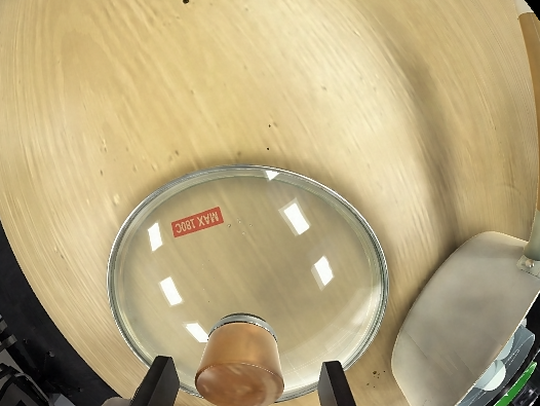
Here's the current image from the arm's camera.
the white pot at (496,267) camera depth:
3.4 in
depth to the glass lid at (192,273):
3.8 in
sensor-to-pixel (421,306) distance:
4.7 in
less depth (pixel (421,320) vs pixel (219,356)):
Pixel (219,356)
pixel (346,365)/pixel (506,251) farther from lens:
Pixel (346,365)
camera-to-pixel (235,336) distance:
3.2 in
